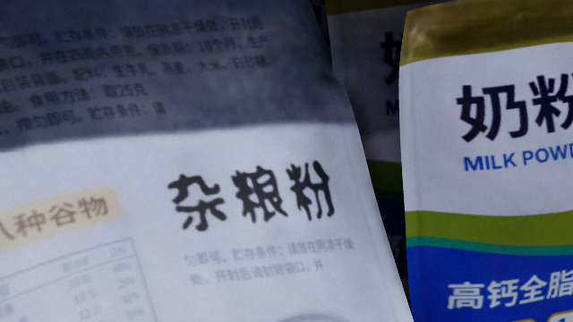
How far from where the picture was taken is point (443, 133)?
102.9cm

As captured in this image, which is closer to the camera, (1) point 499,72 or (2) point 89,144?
(2) point 89,144

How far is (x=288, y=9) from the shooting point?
3.489 feet

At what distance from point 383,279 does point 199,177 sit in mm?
113

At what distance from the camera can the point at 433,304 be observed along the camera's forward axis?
3.439 feet

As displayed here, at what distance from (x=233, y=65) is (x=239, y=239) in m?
0.09

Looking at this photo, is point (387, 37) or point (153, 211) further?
point (387, 37)

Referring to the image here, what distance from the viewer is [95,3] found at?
100.0 centimetres

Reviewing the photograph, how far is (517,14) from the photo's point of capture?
3.424ft

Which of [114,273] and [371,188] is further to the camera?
[371,188]

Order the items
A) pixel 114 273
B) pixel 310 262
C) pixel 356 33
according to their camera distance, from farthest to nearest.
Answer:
pixel 356 33
pixel 310 262
pixel 114 273

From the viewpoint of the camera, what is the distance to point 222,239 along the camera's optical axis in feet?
3.19

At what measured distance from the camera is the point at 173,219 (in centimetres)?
96.3

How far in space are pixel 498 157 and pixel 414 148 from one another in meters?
0.04

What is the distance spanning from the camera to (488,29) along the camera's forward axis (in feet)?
3.40

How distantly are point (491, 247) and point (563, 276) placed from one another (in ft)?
0.14

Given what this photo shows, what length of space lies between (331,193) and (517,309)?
0.11 metres

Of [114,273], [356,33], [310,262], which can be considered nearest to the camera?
[114,273]

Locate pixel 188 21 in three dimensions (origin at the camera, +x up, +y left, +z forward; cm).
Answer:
(6.5, 4.6, 102.1)

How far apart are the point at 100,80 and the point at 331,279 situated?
14.1cm

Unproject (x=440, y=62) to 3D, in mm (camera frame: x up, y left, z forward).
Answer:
(46, -72, 1023)

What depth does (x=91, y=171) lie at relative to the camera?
3.117 feet

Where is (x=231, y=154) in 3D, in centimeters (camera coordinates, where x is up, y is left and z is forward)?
(0.3, 2.5, 99.7)
